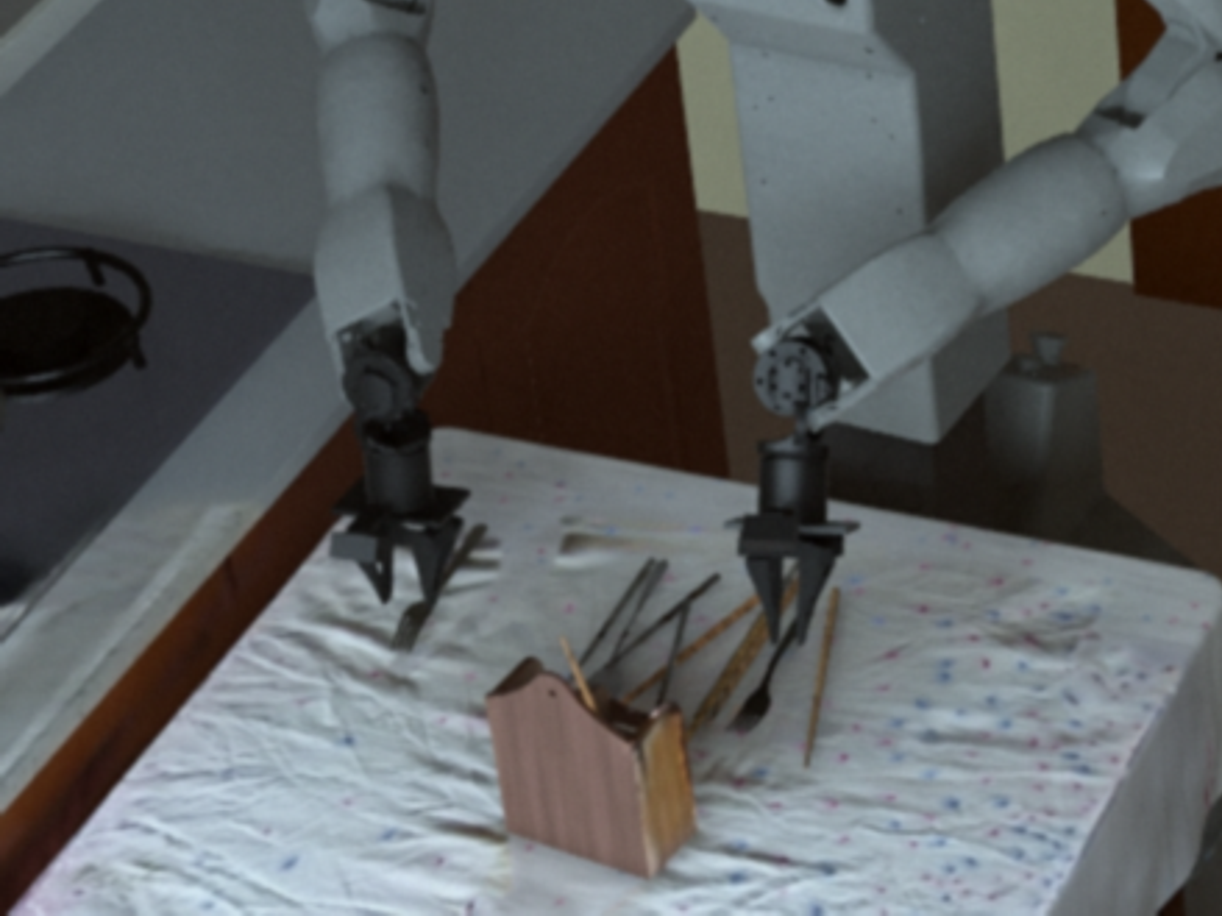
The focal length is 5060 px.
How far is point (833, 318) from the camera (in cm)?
414.3
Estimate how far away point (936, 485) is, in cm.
461.0
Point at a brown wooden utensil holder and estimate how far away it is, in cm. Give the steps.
Position in the image: (624, 786)
Opposite edges: (490, 736), (692, 801)
Size in the image = √((692 − 490)² + (801 − 736)²) = 212 px
Actual size ≈ 17.3 cm
Depth = focal length × actual size ÷ size in the image = 5060 × 17.3 ÷ 212 = 412.9 cm
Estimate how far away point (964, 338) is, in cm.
454.5
